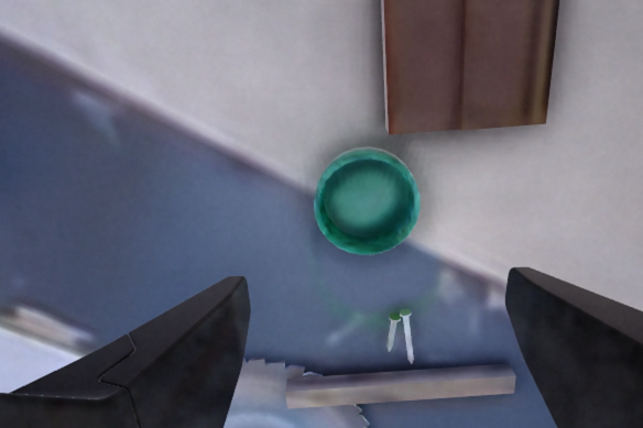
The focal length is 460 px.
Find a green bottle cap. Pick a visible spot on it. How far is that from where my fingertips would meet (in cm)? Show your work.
Where the fingertips would meet: pixel (377, 292), depth ≈ 11.1 cm
Green bottle cap: pixel (385, 194), depth ≈ 17.4 cm
Ahead = object depth - fingertip depth = 17.4 - 11.1 = 6.3 cm
Right of the fingertips ≈ 0.7 cm
Down from the fingertips ≈ -3.3 cm
Distance = √(ahead² + right² + down²) = √(6.3² + 0.7² + (-3.3)²) = 7.1 cm
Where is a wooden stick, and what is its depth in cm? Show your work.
Position in the image: (363, 383)
Opposite edges: (285, 393), (516, 378)
Size in the image = √((516 - 285)² + (393 - 378)²) = 231 px
Real size ≈ 10.3 cm
Distance = focal length · real size / size in the image = 460 · 10.3 / 231 = 20.5 cm
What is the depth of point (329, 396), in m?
0.205
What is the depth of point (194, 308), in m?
0.087
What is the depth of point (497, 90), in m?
0.145
